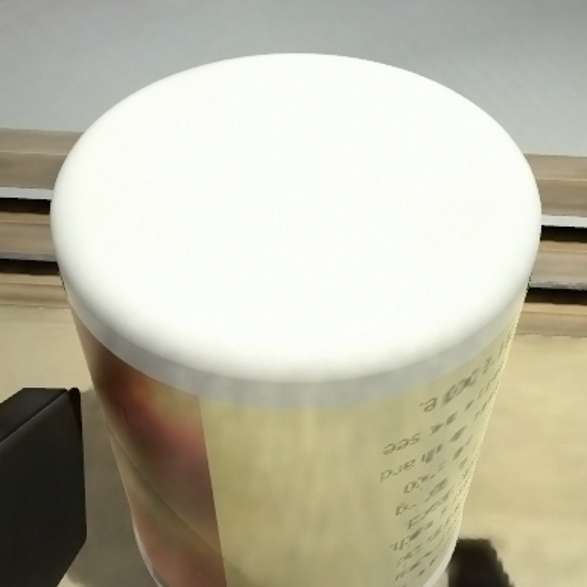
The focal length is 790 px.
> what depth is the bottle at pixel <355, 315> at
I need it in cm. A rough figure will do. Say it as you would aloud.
seven centimetres
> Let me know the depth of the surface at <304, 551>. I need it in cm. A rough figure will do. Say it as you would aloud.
nine centimetres
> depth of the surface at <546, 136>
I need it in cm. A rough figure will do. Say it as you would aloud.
twenty-six centimetres
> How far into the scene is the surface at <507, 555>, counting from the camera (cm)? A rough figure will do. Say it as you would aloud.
sixteen centimetres
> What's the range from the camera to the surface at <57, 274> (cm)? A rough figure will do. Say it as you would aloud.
twenty centimetres
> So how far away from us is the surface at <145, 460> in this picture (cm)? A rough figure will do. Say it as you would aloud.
nine centimetres
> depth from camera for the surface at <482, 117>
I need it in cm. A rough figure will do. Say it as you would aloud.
nine centimetres
